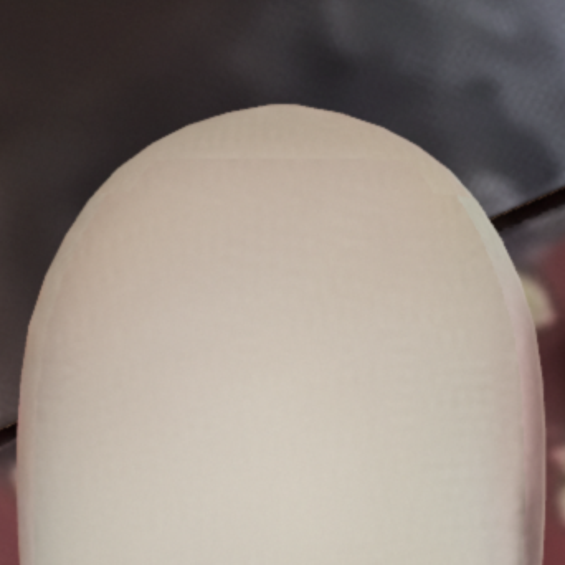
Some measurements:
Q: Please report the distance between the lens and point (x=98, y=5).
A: 0.204 m
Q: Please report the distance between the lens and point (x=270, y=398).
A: 0.105 m
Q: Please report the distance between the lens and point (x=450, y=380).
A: 0.107 m
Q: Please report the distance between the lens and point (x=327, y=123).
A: 0.125 m
